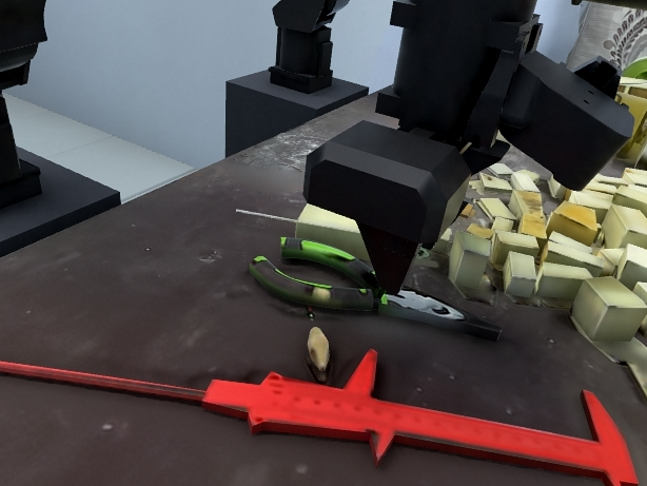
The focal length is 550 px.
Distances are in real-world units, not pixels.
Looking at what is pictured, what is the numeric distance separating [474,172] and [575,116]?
3.68 inches

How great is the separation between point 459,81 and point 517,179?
0.30 metres

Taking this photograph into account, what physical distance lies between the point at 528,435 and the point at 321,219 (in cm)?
19.7

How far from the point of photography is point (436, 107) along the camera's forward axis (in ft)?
0.84

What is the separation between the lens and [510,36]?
23.2cm

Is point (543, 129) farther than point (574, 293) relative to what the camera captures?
No

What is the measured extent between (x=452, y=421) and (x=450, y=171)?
0.12 meters

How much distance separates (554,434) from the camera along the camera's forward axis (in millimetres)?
266

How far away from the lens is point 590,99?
247 millimetres

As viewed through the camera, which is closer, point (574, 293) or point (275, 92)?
point (574, 293)

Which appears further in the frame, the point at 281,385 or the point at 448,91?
the point at 281,385

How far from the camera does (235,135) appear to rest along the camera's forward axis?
0.75 m

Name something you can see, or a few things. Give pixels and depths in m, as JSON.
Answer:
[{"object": "red caliper", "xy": [397, 423], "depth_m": 0.261}]

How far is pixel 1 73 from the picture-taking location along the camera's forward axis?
0.40 m

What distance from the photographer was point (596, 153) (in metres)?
0.23

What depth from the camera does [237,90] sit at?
2.365 ft

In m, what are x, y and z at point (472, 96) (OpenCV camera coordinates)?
(0.068, -0.066, 0.251)

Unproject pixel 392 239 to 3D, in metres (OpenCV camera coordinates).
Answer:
(0.036, -0.002, 0.283)
